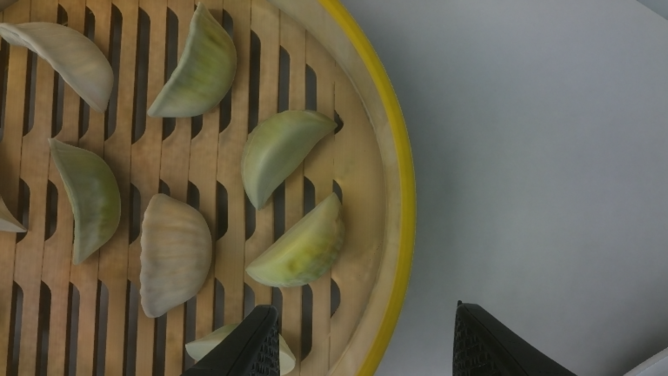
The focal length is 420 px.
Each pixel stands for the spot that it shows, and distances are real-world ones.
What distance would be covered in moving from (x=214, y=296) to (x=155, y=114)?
0.091 meters

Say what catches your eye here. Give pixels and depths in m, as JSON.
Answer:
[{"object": "beige dumpling", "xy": [164, 285], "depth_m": 0.185}, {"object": "green dumpling", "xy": [203, 43], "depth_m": 0.187}]

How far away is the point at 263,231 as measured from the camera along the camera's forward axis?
0.672 feet

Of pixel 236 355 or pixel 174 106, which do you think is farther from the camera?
pixel 174 106

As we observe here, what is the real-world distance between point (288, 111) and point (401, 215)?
0.232 ft

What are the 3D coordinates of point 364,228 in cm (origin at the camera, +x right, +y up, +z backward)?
(1.5, -2.0, -20.4)

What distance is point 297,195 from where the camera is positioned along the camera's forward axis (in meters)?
0.206

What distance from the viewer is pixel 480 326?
0.320ft

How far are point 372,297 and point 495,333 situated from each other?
10.7cm

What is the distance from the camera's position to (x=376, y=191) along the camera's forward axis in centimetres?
20.5

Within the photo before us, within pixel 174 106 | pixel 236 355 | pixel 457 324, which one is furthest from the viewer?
pixel 174 106

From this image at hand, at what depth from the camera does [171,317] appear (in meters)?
0.203

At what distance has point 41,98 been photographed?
0.211 m

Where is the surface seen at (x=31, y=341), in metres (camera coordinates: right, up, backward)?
(-0.145, -0.074, -0.203)

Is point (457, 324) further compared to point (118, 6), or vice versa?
point (118, 6)

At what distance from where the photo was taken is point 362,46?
163 millimetres

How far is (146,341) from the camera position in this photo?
0.664 ft

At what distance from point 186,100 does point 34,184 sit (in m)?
0.090
